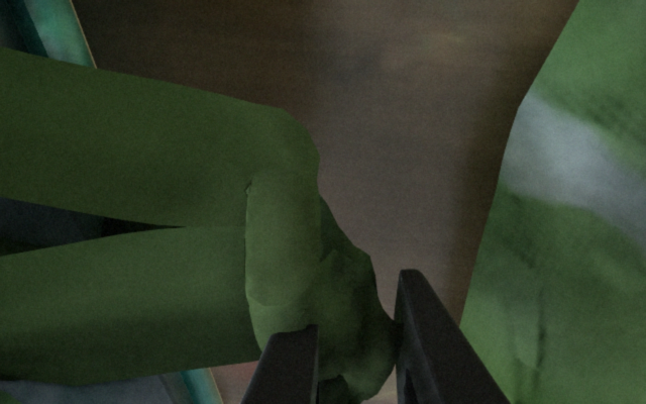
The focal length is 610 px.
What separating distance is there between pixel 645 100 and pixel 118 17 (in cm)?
11.3

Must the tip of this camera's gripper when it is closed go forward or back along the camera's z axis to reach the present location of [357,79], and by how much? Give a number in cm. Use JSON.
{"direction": "forward", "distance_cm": 4.4}

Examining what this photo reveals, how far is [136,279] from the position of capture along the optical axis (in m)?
0.085

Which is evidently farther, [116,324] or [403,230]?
[403,230]

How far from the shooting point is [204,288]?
0.088m

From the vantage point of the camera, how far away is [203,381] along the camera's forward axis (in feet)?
0.664

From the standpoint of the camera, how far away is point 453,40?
0.132 metres

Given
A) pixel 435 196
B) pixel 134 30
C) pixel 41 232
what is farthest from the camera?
pixel 435 196

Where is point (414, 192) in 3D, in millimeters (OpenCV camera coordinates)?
(26, -3, 174)

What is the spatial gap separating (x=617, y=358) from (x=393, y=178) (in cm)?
7.3

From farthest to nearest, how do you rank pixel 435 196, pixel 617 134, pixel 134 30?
pixel 435 196 > pixel 134 30 > pixel 617 134

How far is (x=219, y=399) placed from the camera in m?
0.226

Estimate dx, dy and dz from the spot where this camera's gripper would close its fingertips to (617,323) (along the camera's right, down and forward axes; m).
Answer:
(0.052, 0.009, 0.019)

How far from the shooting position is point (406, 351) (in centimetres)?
8.9

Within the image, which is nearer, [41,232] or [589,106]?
[589,106]

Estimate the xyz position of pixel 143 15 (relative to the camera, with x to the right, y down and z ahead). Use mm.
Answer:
(-42, -43, 142)

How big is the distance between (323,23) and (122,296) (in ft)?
0.254

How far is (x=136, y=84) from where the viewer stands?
8.5cm

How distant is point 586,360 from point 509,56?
0.220 feet

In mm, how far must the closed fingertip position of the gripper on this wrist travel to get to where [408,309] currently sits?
16

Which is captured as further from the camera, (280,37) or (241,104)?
(280,37)

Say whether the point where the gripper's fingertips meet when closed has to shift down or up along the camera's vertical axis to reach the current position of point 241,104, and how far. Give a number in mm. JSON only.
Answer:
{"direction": "up", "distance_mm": 29}

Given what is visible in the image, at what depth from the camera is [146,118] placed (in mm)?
83

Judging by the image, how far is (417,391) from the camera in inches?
3.19

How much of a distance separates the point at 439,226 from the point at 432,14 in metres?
0.074

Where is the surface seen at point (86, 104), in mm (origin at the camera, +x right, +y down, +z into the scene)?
(-31, -13, 81)
